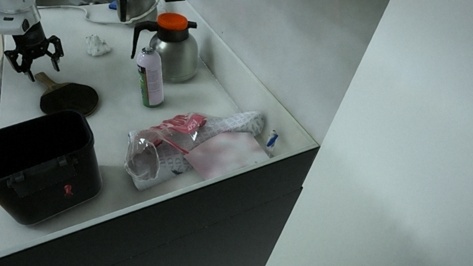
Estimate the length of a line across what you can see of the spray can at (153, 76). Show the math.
Real size ≈ 6.1 cm
Edge pixels: (139, 78), (162, 75)
Size in pixels = √((162 − 139)² + (78 − 75)²) = 23 px
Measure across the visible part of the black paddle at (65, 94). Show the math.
Real size ≈ 15.3 cm
Edge pixels: (43, 93), (98, 96)
Size in pixels = √((98 − 43)² + (96 − 93)²) = 55 px
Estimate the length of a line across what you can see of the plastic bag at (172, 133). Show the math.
Real size ≈ 20.5 cm
Edge pixels: (126, 169), (202, 112)
Size in pixels = √((202 − 126)² + (169 − 112)²) = 95 px
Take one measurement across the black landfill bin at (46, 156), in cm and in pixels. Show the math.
Real size ≈ 19.4 cm
Edge pixels: (21, 122), (50, 217)
Size in pixels = √((50 − 21)² + (217 − 122)²) = 99 px
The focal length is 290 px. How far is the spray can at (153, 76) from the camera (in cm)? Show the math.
Distance from the camera = focal length × real size / size in pixels = 290 × 6.1 / 23 = 76.9 cm
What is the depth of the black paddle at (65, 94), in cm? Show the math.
Distance from the camera = focal length × real size / size in pixels = 290 × 15.3 / 55 = 80.7 cm
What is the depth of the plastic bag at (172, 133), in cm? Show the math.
Distance from the camera = focal length × real size / size in pixels = 290 × 20.5 / 95 = 62.6 cm
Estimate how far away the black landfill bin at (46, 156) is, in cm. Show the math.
Distance from the camera = focal length × real size / size in pixels = 290 × 19.4 / 99 = 56.8 cm
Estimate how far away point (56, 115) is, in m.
0.582
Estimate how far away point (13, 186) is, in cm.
46.1
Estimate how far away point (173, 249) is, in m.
0.609
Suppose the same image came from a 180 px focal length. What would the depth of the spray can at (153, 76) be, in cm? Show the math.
Distance from the camera = focal length × real size / size in pixels = 180 × 6.1 / 23 = 47.7 cm
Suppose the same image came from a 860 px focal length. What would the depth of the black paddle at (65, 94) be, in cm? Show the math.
Distance from the camera = focal length × real size / size in pixels = 860 × 15.3 / 55 = 239.2 cm
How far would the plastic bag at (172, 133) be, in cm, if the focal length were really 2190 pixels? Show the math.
Distance from the camera = focal length × real size / size in pixels = 2190 × 20.5 / 95 = 472.6 cm
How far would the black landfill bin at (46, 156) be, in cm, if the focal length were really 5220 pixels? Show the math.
Distance from the camera = focal length × real size / size in pixels = 5220 × 19.4 / 99 = 1022.9 cm
